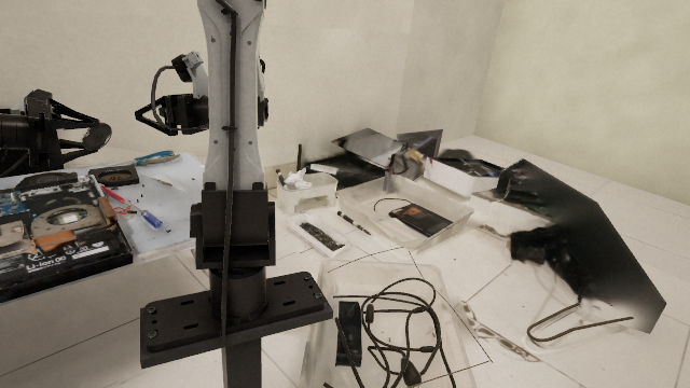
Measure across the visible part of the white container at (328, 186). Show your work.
Physical span ≈ 20.2 cm
Edge pixels: (277, 198), (336, 186)
Apparent span = √((336 − 277)² + (198 − 186)²) = 60 px
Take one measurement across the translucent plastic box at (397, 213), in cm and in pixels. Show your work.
Physical span ≈ 39.5 cm
Edge pixels: (343, 188), (449, 237)
Apparent span = √((449 − 343)² + (237 − 188)²) = 117 px
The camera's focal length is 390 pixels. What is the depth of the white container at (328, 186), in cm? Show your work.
Distance from the camera = focal length × physical span / apparent span = 390 × 20.2 / 60 = 131.3 cm
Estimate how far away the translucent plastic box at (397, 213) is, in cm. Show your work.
Distance from the camera = focal length × physical span / apparent span = 390 × 39.5 / 117 = 131.7 cm
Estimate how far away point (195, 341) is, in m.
0.407
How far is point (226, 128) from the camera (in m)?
0.379
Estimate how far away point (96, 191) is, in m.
0.673
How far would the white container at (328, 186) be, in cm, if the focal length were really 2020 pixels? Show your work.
Distance from the camera = focal length × physical span / apparent span = 2020 × 20.2 / 60 = 680.1 cm
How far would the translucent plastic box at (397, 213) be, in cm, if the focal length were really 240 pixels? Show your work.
Distance from the camera = focal length × physical span / apparent span = 240 × 39.5 / 117 = 81.0 cm
